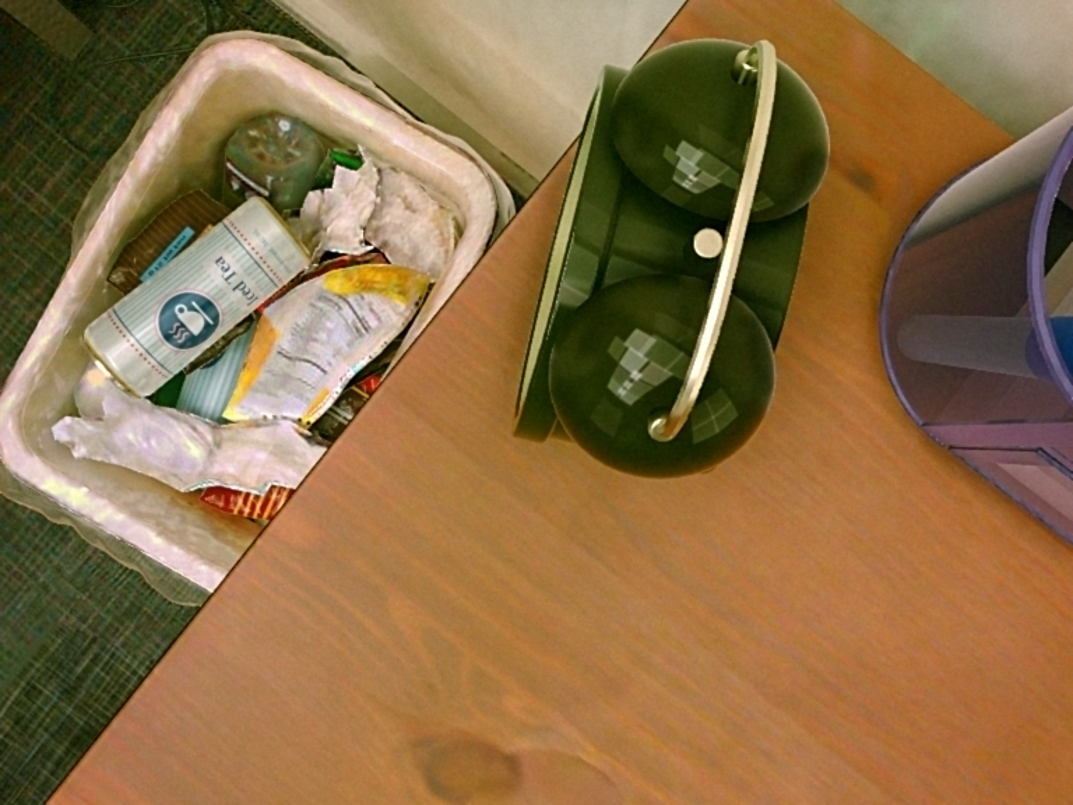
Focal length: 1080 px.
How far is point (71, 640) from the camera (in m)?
1.07
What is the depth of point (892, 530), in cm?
32.4
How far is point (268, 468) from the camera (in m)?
0.71
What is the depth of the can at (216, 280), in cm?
65.6
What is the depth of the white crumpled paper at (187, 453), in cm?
76.7
